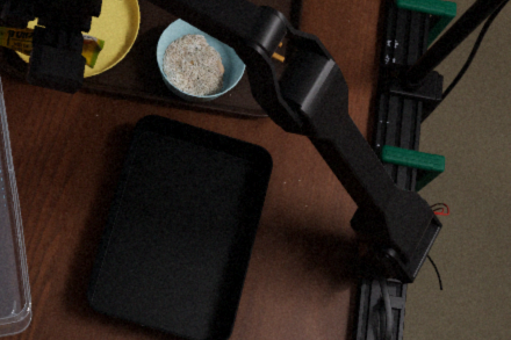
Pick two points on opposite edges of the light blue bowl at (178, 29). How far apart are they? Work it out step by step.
Real size ≈ 11.4 cm
Opposite edges: (157, 45), (232, 87)
Apparent size = √((232 - 157)² + (87 - 45)²) = 86 px
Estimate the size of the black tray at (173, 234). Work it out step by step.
Real size ≈ 26.6 cm
Opposite edges: (153, 329), (212, 131)
Apparent size = √((212 - 153)² + (329 - 131)²) = 207 px
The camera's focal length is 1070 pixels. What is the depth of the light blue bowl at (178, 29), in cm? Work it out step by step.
Depth = focal length × real size / apparent size = 1070 × 11.4 / 86 = 141.8 cm
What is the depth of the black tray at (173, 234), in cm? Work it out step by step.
Depth = focal length × real size / apparent size = 1070 × 26.6 / 207 = 137.5 cm
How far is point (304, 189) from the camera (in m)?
1.414
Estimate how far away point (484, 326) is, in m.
2.157
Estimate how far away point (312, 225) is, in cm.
139.9
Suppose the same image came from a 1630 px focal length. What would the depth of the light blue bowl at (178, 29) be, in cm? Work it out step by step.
Depth = focal length × real size / apparent size = 1630 × 11.4 / 86 = 216.1 cm
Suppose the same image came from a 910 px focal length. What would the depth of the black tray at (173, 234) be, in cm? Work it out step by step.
Depth = focal length × real size / apparent size = 910 × 26.6 / 207 = 116.9 cm
